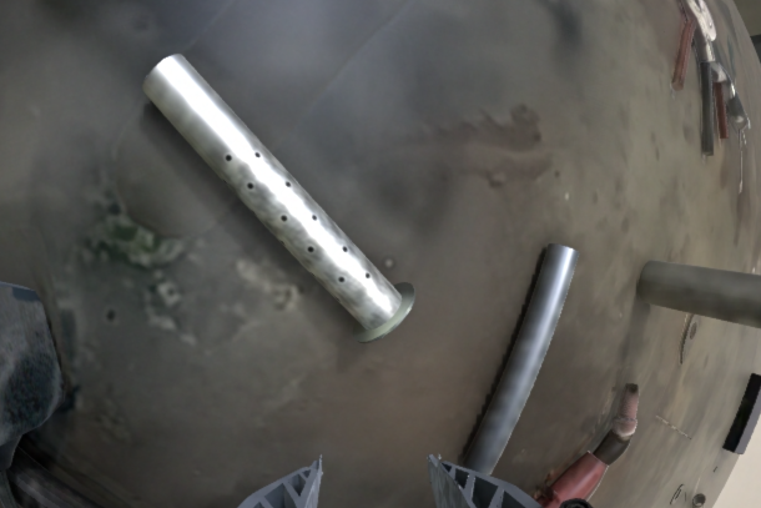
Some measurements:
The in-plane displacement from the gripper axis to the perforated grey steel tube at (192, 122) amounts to 0.071 m to the left and 0.118 m up.
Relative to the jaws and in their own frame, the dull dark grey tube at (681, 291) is 0.264 m to the right, 0.027 m up and 0.120 m forward.
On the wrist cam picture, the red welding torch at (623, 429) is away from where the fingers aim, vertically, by 0.097 m down.
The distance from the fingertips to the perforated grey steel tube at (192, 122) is 0.139 m.
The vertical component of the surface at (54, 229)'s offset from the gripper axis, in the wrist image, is 0.076 m up.
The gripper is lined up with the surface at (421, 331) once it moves 0.031 m to the right and 0.020 m up.
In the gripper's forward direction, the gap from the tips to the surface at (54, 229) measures 0.024 m.
